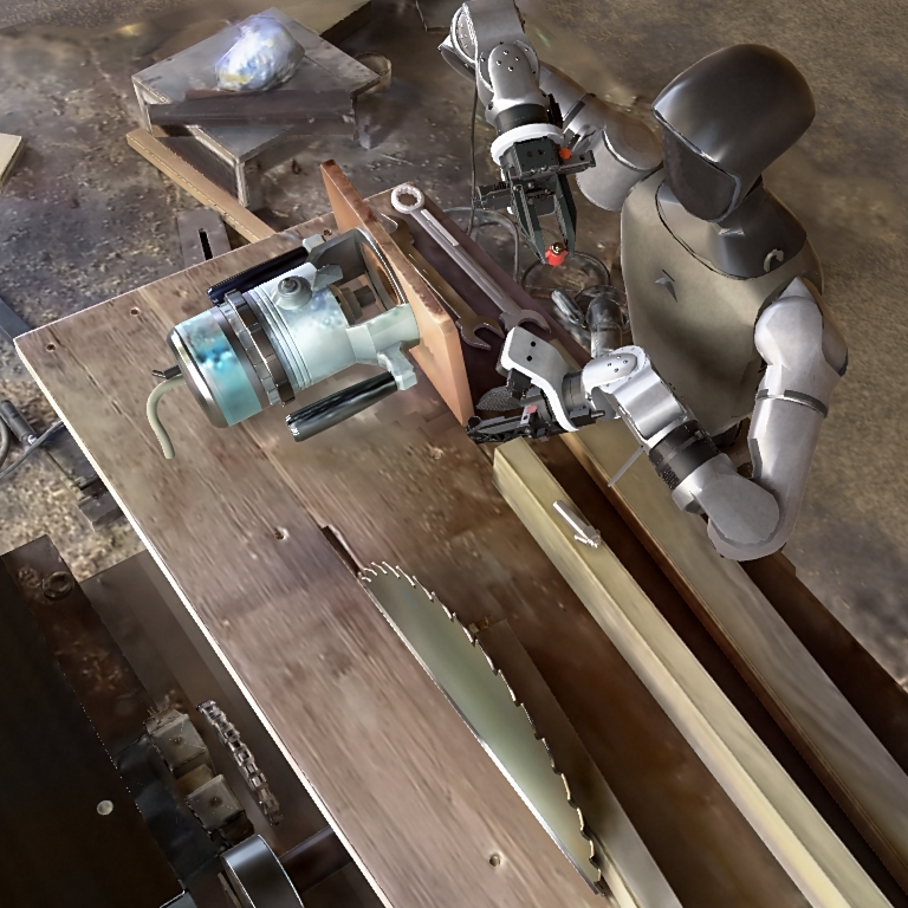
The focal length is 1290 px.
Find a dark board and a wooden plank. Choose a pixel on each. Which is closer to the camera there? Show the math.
Dark board: pixel (186, 121), depth ≈ 263.2 cm
Wooden plank: pixel (802, 844), depth ≈ 105.9 cm
Depths: 105.9 < 263.2
Closer: wooden plank
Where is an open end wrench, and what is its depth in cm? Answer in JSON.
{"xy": [467, 316], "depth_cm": 145.6}
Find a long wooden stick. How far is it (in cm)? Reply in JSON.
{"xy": [198, 183], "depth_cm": 274.6}
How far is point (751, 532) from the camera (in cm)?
114.8
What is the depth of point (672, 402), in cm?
119.1
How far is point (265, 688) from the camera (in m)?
1.161
